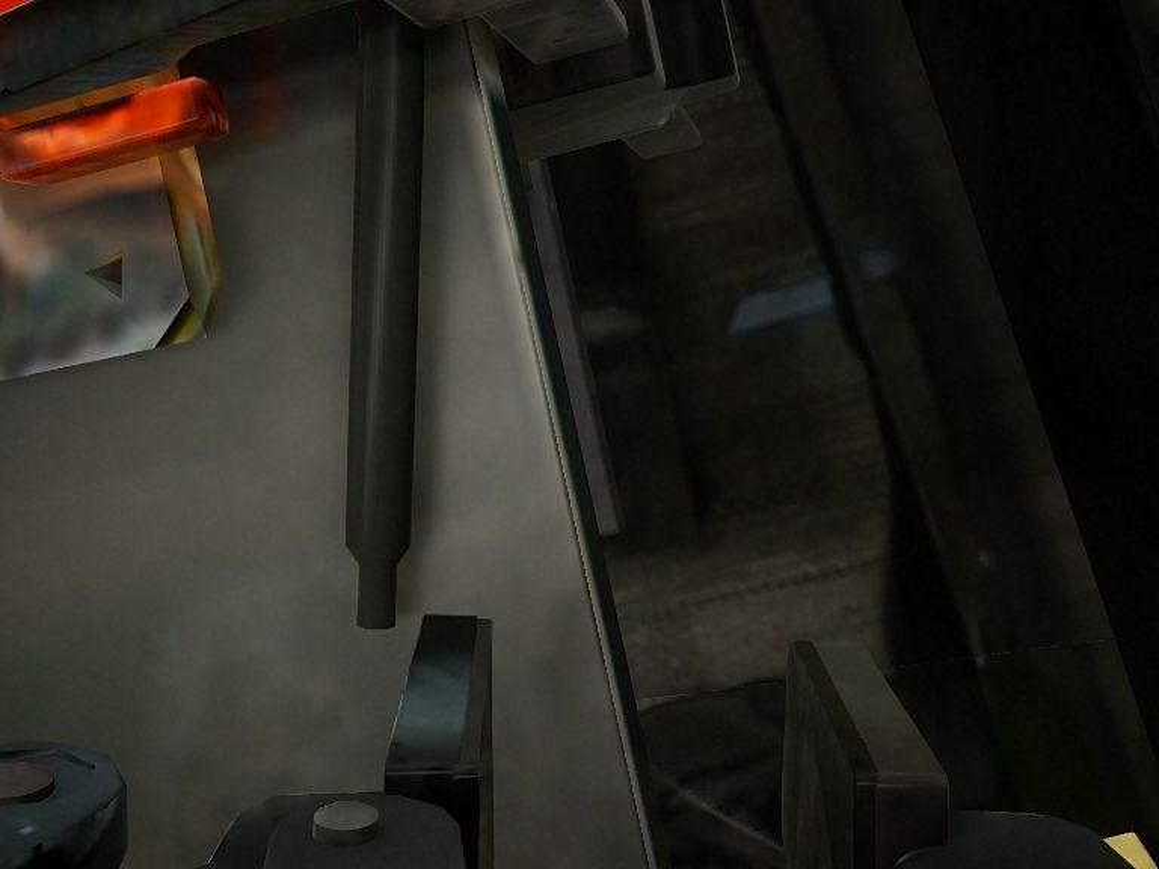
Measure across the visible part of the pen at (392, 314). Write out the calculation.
Real span ≈ 1.0 cm
Edge pixels: (350, 314), (417, 315)
Apparent span = √((417 - 350)² + (315 - 314)²) = 67 px
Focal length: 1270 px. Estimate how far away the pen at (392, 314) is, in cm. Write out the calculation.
Depth = focal length · real span / apparent span = 1270 · 1.0 / 67 = 19.0 cm
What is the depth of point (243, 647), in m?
0.213
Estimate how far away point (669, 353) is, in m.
1.042
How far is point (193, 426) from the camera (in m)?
0.210
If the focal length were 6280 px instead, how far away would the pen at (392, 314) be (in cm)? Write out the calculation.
Depth = focal length · real span / apparent span = 6280 · 1.0 / 67 = 93.7 cm
